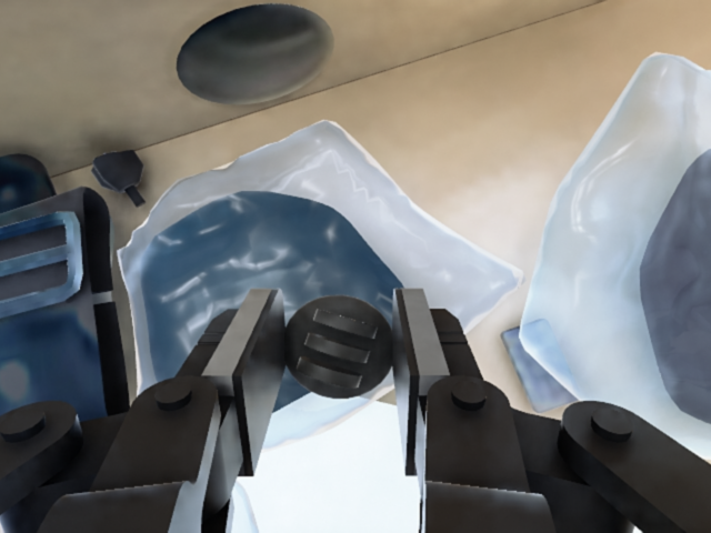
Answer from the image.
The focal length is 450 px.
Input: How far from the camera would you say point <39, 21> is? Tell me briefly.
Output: Maybe 4.5 inches.
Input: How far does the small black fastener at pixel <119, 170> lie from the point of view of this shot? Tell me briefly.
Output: Approximately 6.8 inches.
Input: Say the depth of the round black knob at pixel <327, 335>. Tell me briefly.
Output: I'd say 4.4 inches.
